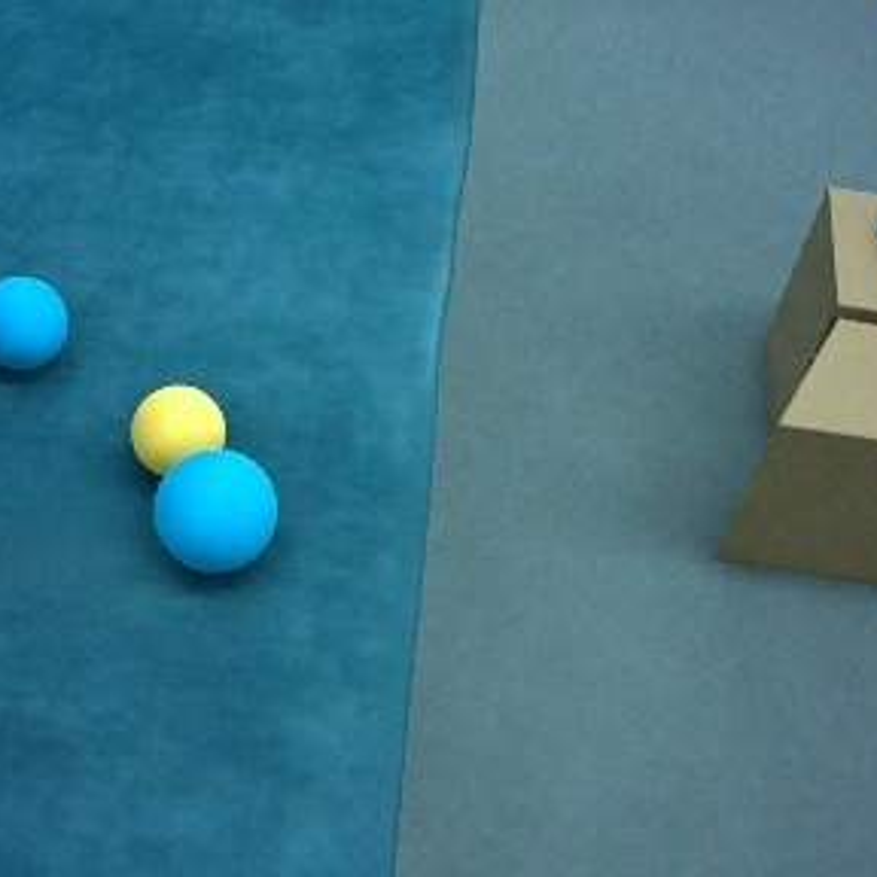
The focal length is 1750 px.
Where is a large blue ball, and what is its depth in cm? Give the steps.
Pixel: (214, 519)
Edge pixels: (156, 511), (277, 511)
Size in the image = 277 - 156 = 121 px
Physical size ~ 6.1 cm
Distance = focal length * physical size / size in the image = 1750 * 6.1 / 121 = 88.2 cm
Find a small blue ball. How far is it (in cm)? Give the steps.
Pixel: (35, 312)
Edge pixels: (21, 277), (21, 368)
Size in the image = 368 - 277 = 91 px
Physical size ~ 4.9 cm
Distance = focal length * physical size / size in the image = 1750 * 4.9 / 91 = 94.2 cm
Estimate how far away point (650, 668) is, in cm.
170.5
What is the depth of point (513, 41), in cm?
216.1
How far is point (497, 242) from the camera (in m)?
1.985
